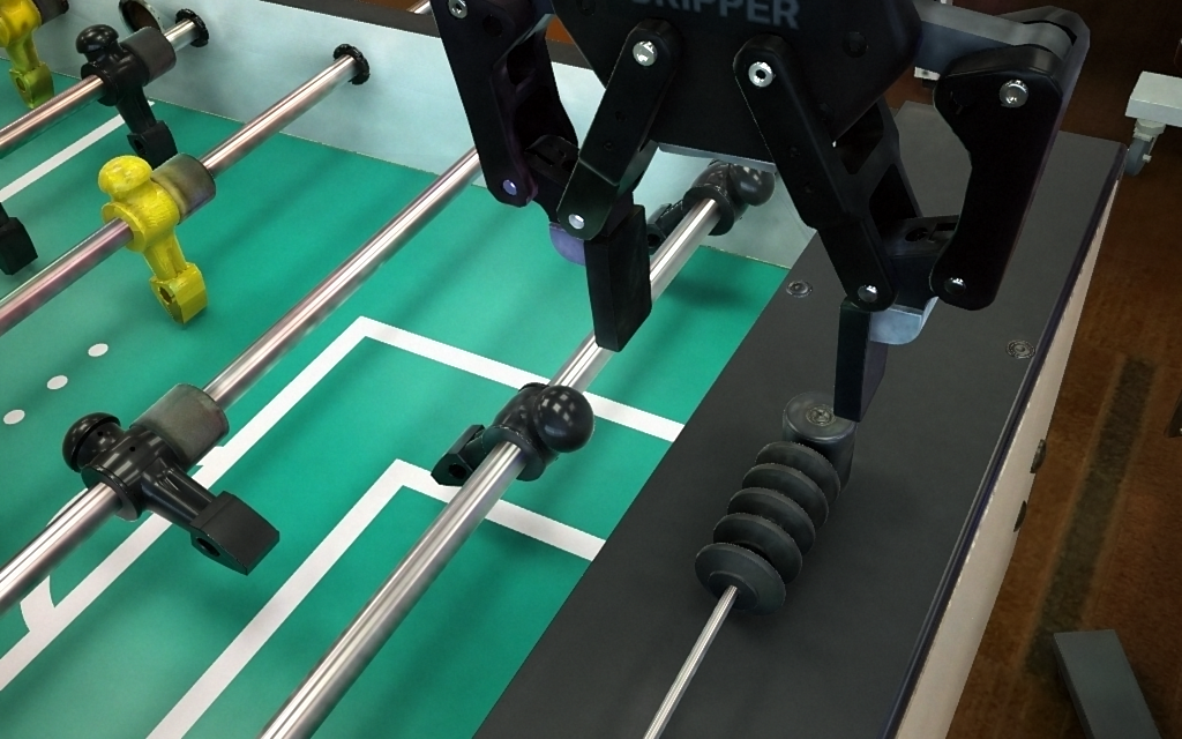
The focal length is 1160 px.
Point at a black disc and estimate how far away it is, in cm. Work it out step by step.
Position in the image: (743, 568)
Endpoints: (698, 553), (782, 604)
Apparent size = √((782 − 698)² + (604 − 553)²) = 98 px
Real size ≈ 3.2 cm
Depth = focal length × real size / apparent size = 1160 × 3.2 / 98 = 37.9 cm
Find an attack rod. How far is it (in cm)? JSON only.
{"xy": [169, 199], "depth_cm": 67.3}
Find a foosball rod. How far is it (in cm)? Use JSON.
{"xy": [501, 449], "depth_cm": 50.6}
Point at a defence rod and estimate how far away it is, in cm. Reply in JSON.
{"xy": [101, 452], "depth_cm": 51.2}
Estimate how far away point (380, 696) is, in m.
0.514
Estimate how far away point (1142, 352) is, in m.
1.715
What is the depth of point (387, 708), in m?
0.510
